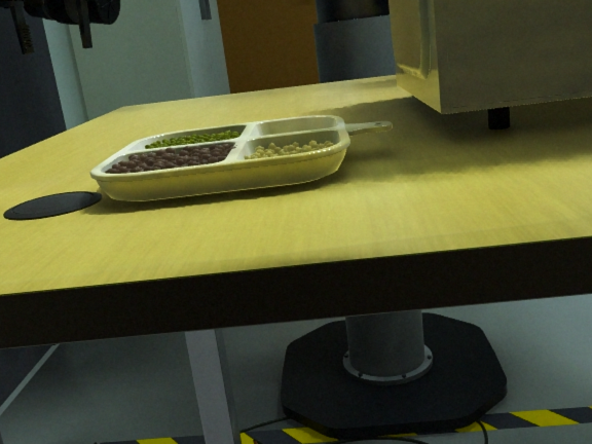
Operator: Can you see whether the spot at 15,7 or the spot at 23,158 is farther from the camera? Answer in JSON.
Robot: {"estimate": "spot at 15,7"}
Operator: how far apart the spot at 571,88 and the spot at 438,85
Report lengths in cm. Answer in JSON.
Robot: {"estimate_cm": 9.3}
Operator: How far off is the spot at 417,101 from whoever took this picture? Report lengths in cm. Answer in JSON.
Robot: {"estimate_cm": 70.2}
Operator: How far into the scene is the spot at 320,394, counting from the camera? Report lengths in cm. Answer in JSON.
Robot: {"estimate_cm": 149.1}
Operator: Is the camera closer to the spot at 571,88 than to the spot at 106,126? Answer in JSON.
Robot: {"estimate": true}
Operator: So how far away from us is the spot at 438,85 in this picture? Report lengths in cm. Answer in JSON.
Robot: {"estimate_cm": 46.3}
